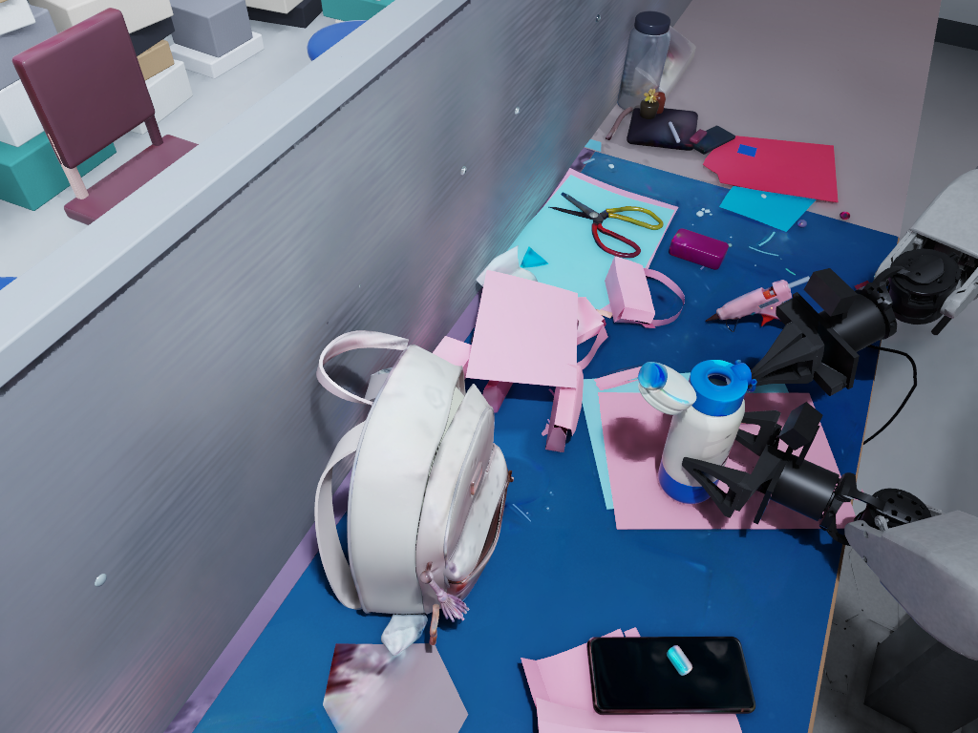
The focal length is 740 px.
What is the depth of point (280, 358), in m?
0.693
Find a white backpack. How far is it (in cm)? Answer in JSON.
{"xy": [400, 514], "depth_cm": 66.2}
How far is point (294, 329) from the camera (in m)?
0.699
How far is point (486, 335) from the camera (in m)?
1.005
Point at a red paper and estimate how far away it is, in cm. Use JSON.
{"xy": [791, 169], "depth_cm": 141.6}
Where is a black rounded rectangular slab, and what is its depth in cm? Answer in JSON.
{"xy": [686, 128], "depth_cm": 148.9}
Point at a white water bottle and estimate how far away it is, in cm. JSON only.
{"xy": [706, 429], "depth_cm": 80.8}
